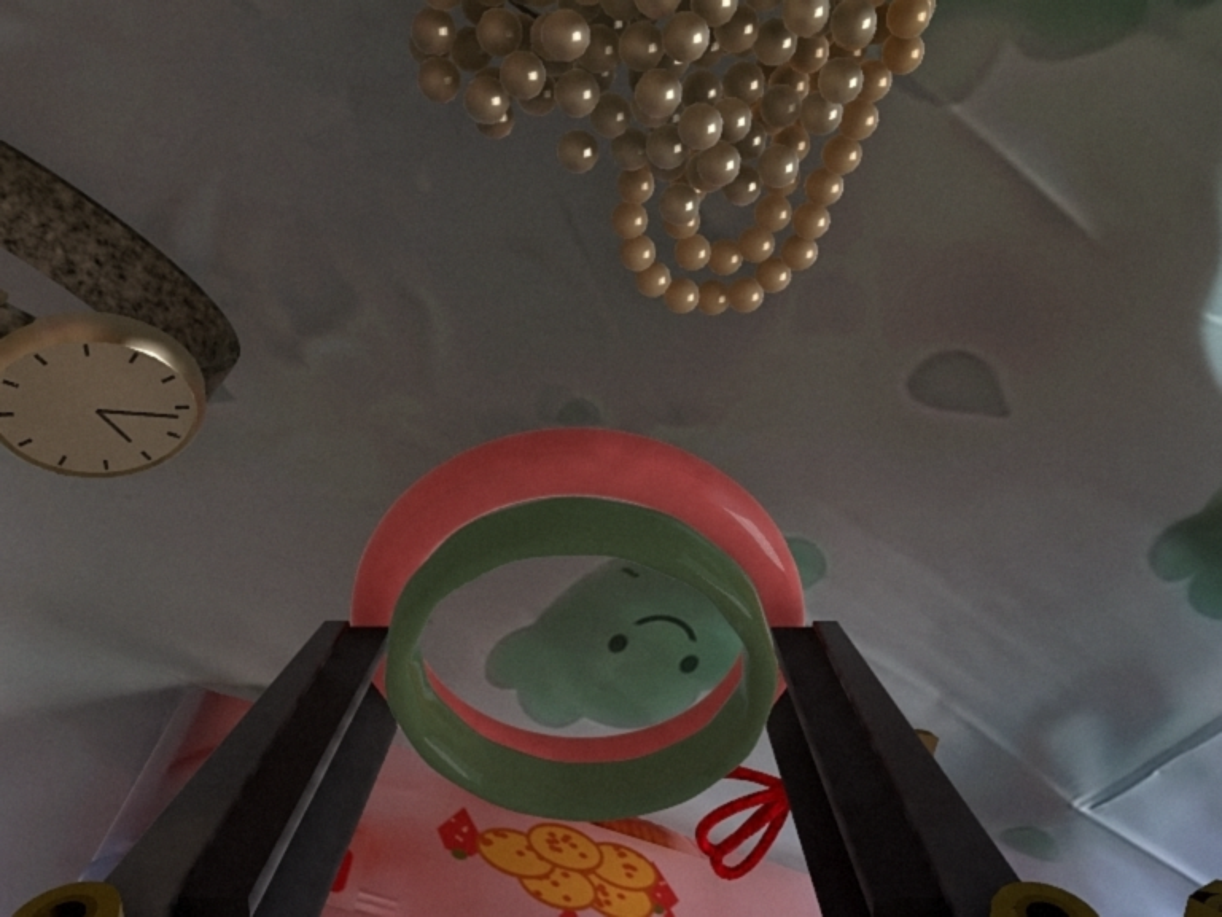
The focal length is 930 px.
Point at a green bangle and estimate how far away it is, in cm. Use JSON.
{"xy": [428, 715], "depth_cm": 17.1}
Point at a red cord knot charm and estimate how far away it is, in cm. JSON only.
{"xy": [778, 807], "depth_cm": 19.6}
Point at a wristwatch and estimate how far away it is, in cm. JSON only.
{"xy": [59, 368], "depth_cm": 11.8}
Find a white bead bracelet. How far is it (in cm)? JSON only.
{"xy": [699, 31], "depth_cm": 10.0}
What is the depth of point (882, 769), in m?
0.122
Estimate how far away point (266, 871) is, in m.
0.105
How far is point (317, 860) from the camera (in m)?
0.127
